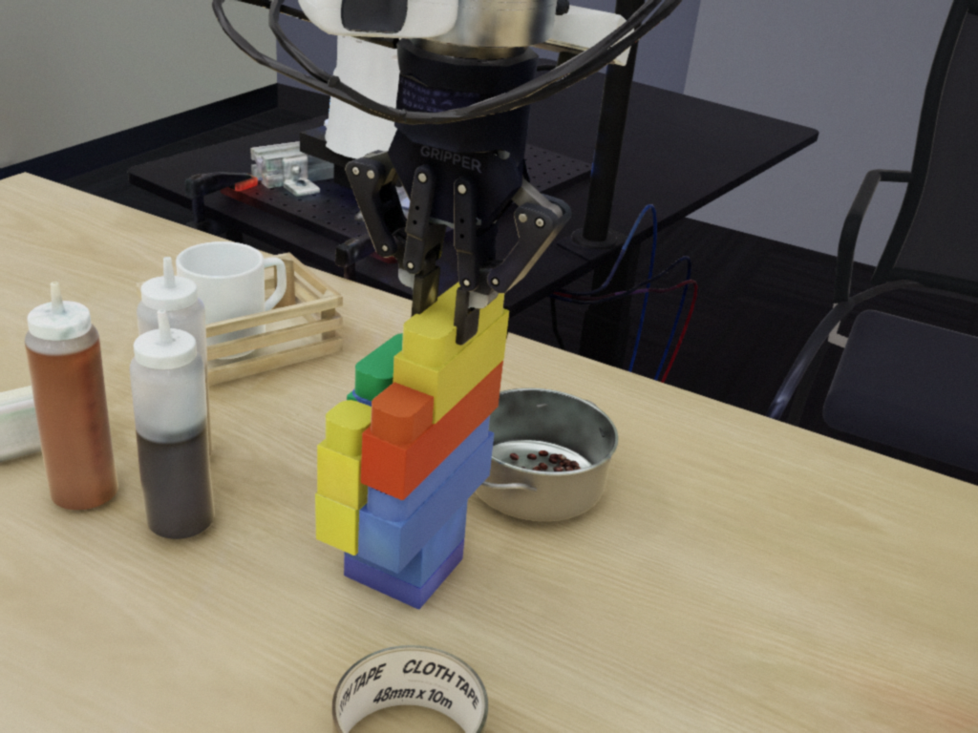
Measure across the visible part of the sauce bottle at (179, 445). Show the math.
Physical span ≈ 4.8 cm
Edge pixels: (137, 450), (208, 443)
Apparent span = √((208 − 137)² + (450 − 443)²) = 71 px
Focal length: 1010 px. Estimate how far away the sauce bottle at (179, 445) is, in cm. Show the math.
Distance from the camera = focal length × physical span / apparent span = 1010 × 4.8 / 71 = 68.3 cm
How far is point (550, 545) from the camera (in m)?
0.77
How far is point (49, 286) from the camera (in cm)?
104.7
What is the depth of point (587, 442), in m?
0.85
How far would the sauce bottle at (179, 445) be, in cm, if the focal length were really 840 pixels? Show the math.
Distance from the camera = focal length × physical span / apparent span = 840 × 4.8 / 71 = 56.8 cm
